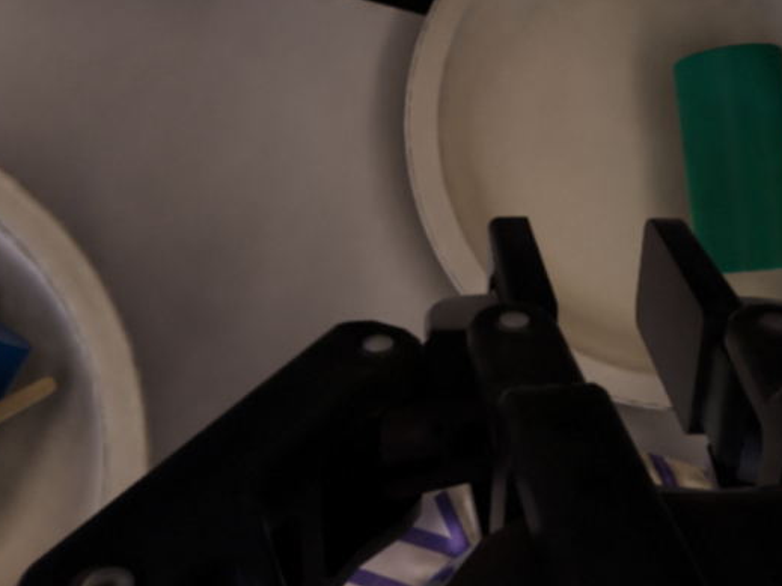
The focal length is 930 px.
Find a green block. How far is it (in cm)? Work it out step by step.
Pixel: (764, 170)
Endpoints: (725, 47), (754, 271)
Span in the image = sqrt((754 - 725)^2 + (271 - 47)^2) = 226 px
Physical span: about 5.9 cm
Depth = focal length * physical span / span in the image = 930 * 5.9 / 226 = 24.3 cm
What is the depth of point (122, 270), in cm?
25.2
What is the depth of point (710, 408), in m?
0.135
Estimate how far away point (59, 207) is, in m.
0.253
